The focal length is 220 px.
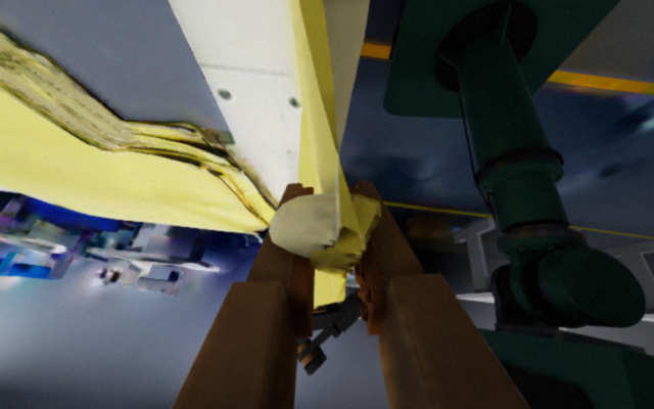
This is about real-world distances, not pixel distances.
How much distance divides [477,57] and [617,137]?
1311 millimetres

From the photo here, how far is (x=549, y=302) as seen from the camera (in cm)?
33.4

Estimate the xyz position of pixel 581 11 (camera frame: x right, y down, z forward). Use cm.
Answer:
(63.8, -48.2, 55.0)

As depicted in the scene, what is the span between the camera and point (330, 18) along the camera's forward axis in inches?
5.55

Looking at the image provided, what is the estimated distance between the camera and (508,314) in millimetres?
417

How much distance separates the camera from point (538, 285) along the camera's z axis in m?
0.347

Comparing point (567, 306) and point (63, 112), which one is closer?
point (63, 112)

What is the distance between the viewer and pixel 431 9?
578 mm

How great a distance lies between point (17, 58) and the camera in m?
0.200

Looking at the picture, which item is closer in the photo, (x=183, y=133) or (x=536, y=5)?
(x=183, y=133)

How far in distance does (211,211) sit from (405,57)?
720mm

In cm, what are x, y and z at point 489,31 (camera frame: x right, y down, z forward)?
(44.1, -46.9, 59.6)

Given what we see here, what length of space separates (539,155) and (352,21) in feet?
1.492

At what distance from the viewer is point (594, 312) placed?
29.5 centimetres

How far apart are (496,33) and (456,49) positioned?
93mm

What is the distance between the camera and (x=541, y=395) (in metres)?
0.276

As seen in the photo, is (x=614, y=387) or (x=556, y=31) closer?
(x=614, y=387)
